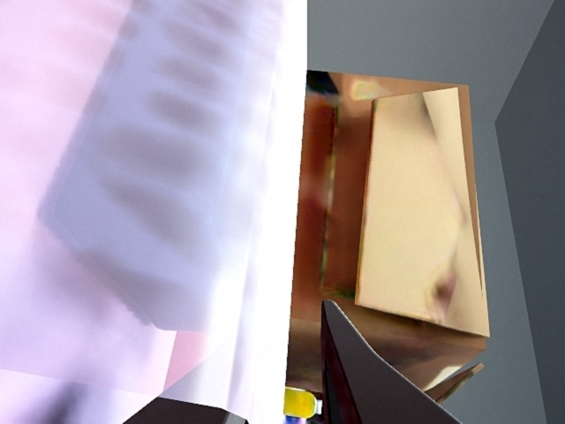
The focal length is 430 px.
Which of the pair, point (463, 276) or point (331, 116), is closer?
point (463, 276)

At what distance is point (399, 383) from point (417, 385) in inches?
26.80

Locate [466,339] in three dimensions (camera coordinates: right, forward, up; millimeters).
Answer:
(202, 469, -140)

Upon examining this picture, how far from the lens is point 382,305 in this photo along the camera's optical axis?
429mm

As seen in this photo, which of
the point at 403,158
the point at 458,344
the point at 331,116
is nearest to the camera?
the point at 458,344

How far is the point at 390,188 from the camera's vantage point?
1.584 feet

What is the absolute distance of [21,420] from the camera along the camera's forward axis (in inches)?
3.15

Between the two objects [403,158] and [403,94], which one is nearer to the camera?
[403,158]

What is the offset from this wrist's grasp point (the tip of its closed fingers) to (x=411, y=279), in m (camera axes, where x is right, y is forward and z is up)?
(0.134, 0.339, -0.043)

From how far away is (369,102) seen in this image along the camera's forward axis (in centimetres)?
62.0

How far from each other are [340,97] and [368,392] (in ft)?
1.965

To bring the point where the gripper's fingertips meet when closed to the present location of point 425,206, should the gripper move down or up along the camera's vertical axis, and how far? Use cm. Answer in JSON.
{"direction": "up", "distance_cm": 3.6}

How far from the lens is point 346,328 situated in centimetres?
9.1

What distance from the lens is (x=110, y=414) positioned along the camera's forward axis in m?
0.116

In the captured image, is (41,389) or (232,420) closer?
(232,420)

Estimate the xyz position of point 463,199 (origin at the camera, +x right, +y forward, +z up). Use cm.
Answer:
(23.0, 54.1, 1.6)

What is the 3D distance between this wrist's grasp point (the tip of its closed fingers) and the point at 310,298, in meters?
0.387

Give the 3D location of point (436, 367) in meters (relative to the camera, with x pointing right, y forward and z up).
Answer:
(0.203, 0.562, -0.205)

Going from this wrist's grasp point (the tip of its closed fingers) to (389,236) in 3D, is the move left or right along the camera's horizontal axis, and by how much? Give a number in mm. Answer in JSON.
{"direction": "right", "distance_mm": 112}

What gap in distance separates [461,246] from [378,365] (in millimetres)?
475

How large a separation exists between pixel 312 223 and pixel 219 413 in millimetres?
480

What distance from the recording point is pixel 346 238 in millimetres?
527

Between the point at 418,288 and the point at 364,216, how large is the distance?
0.313ft

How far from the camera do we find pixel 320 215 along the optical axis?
542 mm

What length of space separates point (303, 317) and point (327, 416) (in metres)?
0.396

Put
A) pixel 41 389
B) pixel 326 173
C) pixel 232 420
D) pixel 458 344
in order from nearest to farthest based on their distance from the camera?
pixel 232 420
pixel 41 389
pixel 458 344
pixel 326 173

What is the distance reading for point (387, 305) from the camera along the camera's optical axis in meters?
0.431
